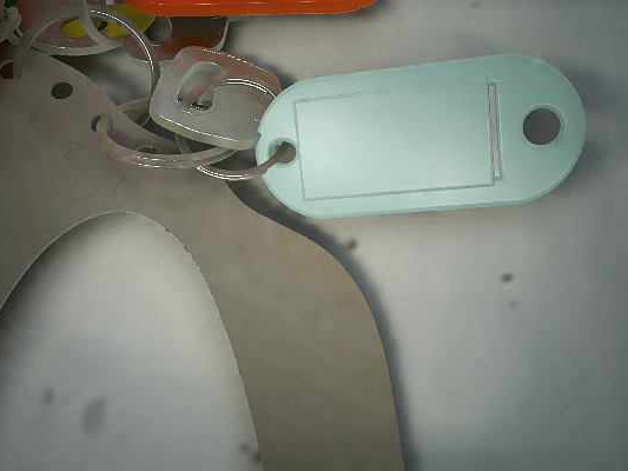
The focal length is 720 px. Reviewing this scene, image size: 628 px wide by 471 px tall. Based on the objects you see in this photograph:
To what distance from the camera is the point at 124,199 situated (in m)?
0.115

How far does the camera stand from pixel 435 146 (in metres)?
0.108

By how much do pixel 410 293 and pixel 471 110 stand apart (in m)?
0.031

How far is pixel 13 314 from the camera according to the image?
4.57 inches

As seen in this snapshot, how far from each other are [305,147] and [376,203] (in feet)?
0.046

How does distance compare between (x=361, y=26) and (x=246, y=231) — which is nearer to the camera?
(x=246, y=231)

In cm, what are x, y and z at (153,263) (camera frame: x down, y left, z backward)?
(0.5, 2.7, -11.9)

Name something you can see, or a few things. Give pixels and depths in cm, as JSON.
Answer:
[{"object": "silver metal key holder", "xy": [292, 311], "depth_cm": 11.1}]

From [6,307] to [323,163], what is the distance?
5.6 cm

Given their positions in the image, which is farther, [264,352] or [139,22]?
[139,22]

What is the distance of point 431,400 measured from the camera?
111 mm

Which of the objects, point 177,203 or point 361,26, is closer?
point 177,203

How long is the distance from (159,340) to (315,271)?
0.027 metres

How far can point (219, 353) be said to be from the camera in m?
0.114

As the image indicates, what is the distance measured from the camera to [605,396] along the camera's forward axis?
0.364 ft

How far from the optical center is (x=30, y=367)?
0.113 meters

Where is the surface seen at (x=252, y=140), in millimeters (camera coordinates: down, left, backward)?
(-15, 10, -113)

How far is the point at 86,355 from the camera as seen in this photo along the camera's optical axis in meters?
0.114
